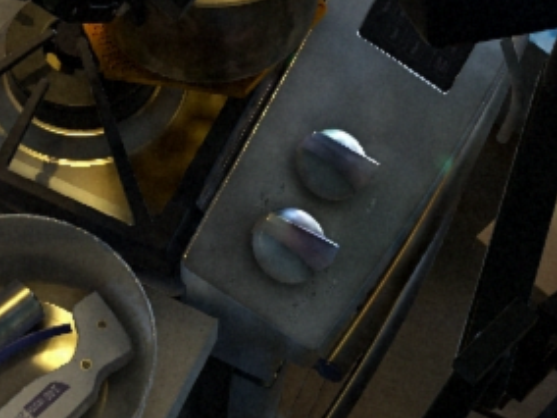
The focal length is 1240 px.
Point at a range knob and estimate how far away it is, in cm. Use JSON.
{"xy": [342, 157], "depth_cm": 83.8}
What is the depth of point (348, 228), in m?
0.85
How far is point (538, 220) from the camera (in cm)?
57.3
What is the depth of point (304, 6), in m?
0.82
